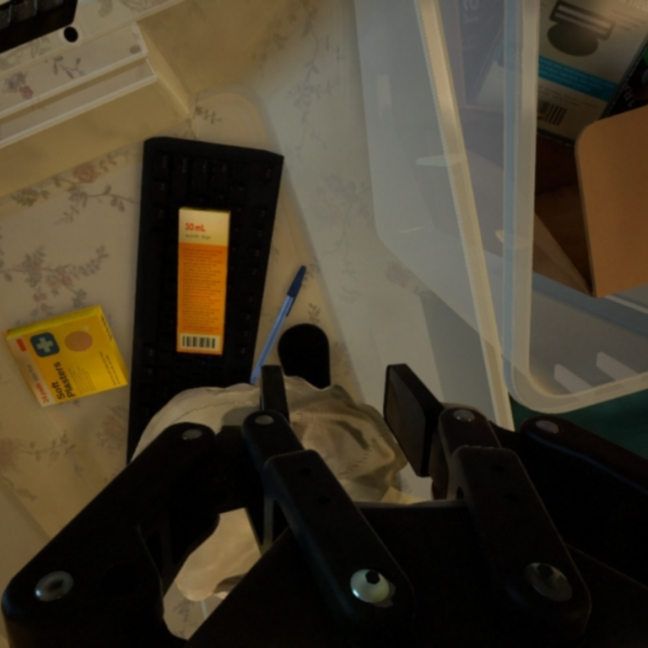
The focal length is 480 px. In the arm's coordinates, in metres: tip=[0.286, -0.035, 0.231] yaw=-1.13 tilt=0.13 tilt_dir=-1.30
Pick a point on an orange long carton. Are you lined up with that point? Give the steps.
Orange long carton: at (201, 224)
Where the gripper would land: (235, 246)
Gap right in the picture: about -0.033 m
Gap up in the picture: about 0.026 m
Picture right, in the arm's axes = (cos(yaw), sin(yaw)) = (cos(-1.13), sin(-1.13)) = (0.427, -0.904)
Picture up, in the arm's axes = (-sin(yaw), cos(yaw)) = (0.904, 0.427)
Move = gap right * picture right + gap up * picture up = -0.033 * (0.427, -0.904) + 0.026 * (0.904, 0.427) = (0.009, 0.041) m
New position = tip + move = (0.286, -0.035) + (0.009, 0.041) = (0.295, 0.006) m
Distance to move = sqrt(0.009^2 + 0.041^2) = 0.042 m
Lined up (within 0.02 m)? 0.042 >= 0.02, so no
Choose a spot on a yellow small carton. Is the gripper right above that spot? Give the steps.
Yellow small carton: at (79, 360)
Where the gripper would land: (235, 246)
Gap right in the picture: about -0.156 m
Gap up in the picture: about -0.106 m
Picture right, in the arm's axes = (cos(yaw), sin(yaw)) = (cos(-1.13), sin(-1.13)) = (0.427, -0.904)
Picture up, in the arm's axes = (-sin(yaw), cos(yaw)) = (0.904, 0.427)
Move = gap right * picture right + gap up * picture up = -0.156 * (0.427, -0.904) + (-0.106) * (0.904, 0.427) = (-0.162, 0.096) m
New position = tip + move = (0.286, -0.035) + (-0.162, 0.096) = (0.124, 0.061) m
Distance to move = sqrt((-0.162)^2 + 0.096^2) = 0.188 m
Lined up (within 0.02 m)? 0.188 >= 0.02, so no
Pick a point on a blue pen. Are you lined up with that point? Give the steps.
Blue pen: at (265, 353)
Where the gripper would land: (235, 246)
Gap right in the picture: about 0.034 m
Gap up in the picture: about -0.123 m
Picture right, in the arm's axes = (cos(yaw), sin(yaw)) = (cos(-1.13), sin(-1.13)) = (0.427, -0.904)
Picture up, in the arm's axes = (-sin(yaw), cos(yaw)) = (0.904, 0.427)
Move = gap right * picture right + gap up * picture up = 0.034 * (0.427, -0.904) + (-0.123) * (0.904, 0.427) = (-0.097, -0.083) m
New position = tip + move = (0.286, -0.035) + (-0.097, -0.083) = (0.189, -0.118) m
Distance to move = sqrt((-0.097)^2 + (-0.083)^2) = 0.128 m
Lined up (within 0.02 m)? 0.128 >= 0.02, so no
